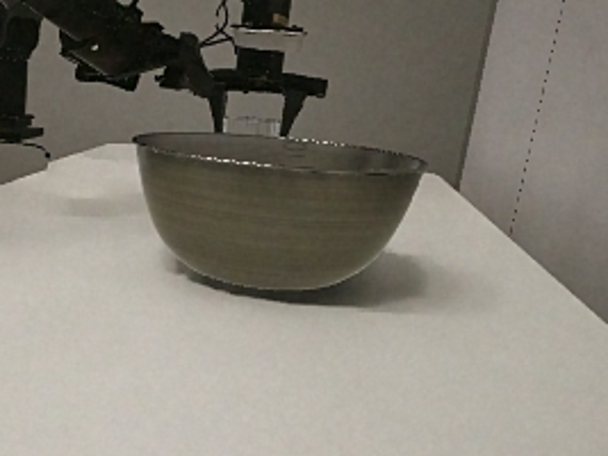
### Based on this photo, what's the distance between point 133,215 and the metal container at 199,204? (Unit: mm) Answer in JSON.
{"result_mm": 282}

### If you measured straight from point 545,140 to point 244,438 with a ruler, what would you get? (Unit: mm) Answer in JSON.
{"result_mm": 728}

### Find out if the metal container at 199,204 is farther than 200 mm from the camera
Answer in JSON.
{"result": true}

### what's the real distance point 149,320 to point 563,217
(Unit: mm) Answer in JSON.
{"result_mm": 536}

